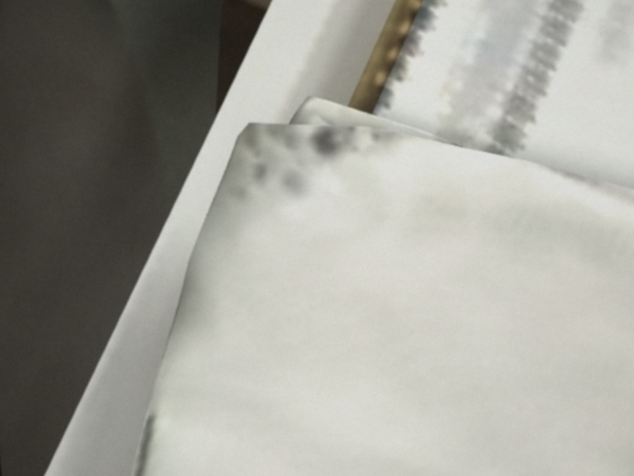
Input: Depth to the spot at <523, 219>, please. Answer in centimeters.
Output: 38 centimeters
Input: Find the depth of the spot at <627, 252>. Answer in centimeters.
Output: 38 centimeters
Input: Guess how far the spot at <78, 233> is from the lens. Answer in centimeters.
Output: 126 centimeters
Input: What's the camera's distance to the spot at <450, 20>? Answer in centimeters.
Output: 42 centimeters
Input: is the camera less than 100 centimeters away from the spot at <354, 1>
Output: yep
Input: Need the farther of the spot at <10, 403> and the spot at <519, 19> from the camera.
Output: the spot at <10, 403>
